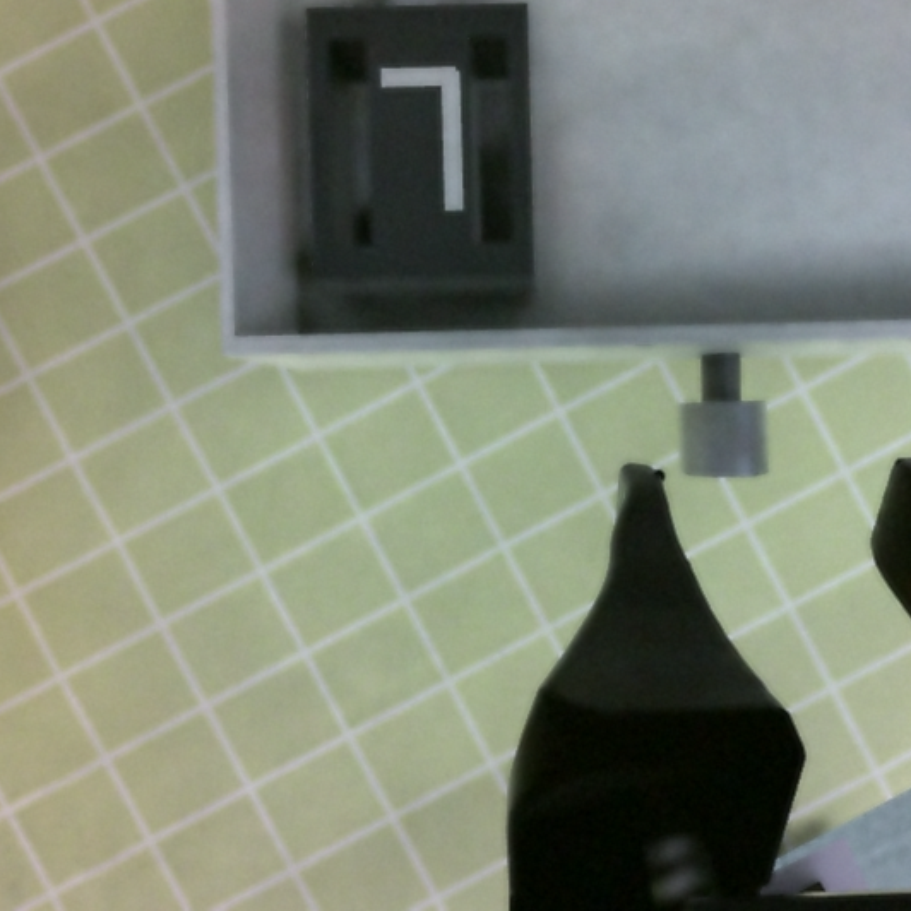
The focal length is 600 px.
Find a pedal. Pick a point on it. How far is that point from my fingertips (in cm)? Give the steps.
Where the fingertips would meet: at (763, 499), depth ~ 12.0 cm
Pedal: at (427, 165), depth ~ 13.9 cm
Forward = object depth - fingertip depth = 13.9 - 12.0 = 1.9 cm
Right of the fingertips ~ -7.2 cm
Down from the fingertips ~ -7.5 cm
Distance = sqrt(forward**2 + right**2 + down**2) = sqrt(1.9**2 + (-7.2)**2 + (-7.5)**2) = 10.6 cm
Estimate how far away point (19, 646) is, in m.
0.251
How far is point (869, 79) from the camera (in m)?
0.158
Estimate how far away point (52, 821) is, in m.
0.252
